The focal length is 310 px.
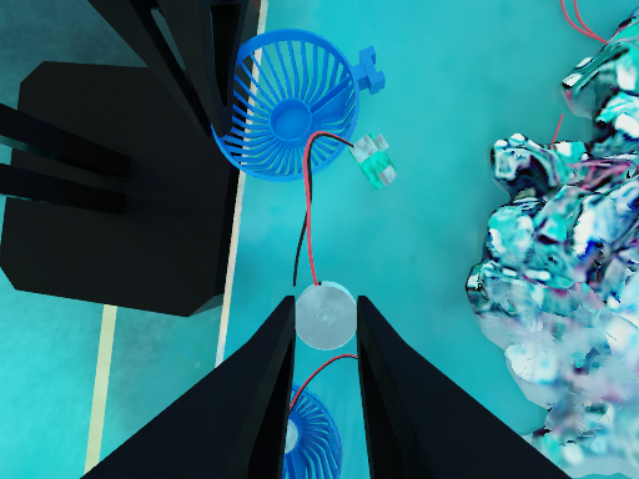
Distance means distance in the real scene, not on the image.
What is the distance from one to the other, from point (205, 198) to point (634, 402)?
77.6cm

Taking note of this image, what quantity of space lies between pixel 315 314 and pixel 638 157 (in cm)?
19.9

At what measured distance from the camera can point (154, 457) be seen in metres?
0.04

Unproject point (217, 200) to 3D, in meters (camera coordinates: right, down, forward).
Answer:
(-0.246, -0.093, 0.763)

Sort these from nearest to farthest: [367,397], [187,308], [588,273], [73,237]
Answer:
1. [367,397]
2. [588,273]
3. [187,308]
4. [73,237]

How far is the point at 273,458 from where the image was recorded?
0.266 feet

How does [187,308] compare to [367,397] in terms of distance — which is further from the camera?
[187,308]

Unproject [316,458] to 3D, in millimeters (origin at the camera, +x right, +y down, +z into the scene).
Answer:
(-2, 153, 210)

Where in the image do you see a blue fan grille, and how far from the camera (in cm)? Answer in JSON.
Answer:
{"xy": [286, 135], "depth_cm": 20.8}

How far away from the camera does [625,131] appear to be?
17.7 cm

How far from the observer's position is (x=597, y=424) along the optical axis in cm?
17.3

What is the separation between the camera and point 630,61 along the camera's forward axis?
18.2 cm

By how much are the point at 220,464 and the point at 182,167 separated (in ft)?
2.73

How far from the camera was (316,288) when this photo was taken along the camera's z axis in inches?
4.34

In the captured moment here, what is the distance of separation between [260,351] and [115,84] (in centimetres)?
99.2

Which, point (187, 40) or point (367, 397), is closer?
point (367, 397)

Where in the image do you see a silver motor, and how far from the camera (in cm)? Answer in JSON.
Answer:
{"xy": [317, 327], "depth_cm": 11.0}

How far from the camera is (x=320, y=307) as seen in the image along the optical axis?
0.11m

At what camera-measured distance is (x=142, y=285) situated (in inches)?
30.65
